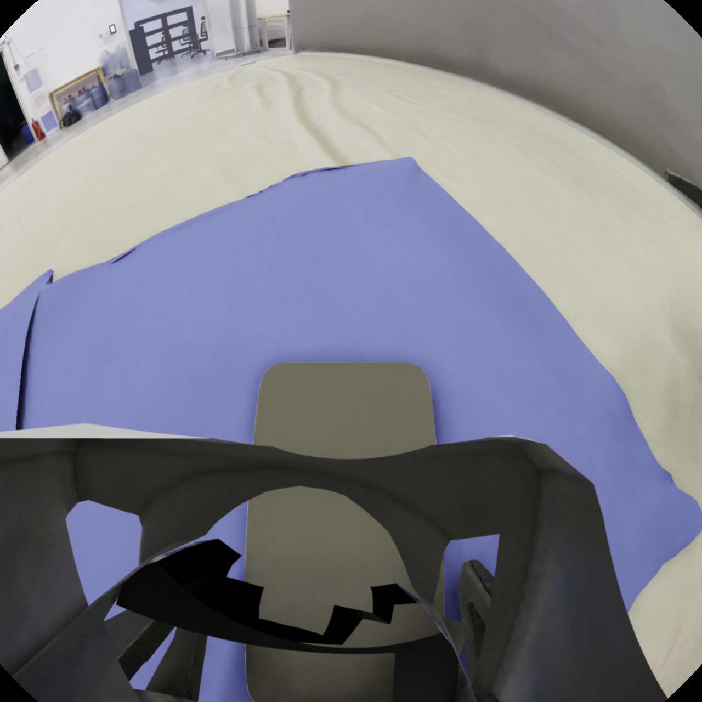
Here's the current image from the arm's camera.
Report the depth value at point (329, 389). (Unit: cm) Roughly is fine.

Somewhere near 14cm.

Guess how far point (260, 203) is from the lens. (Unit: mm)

Maybe 244mm.

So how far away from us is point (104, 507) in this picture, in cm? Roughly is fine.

The depth is 12cm.

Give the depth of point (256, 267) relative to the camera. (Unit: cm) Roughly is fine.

It's about 20cm away.

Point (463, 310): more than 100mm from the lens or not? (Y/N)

Y.

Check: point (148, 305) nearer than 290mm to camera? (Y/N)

Y.

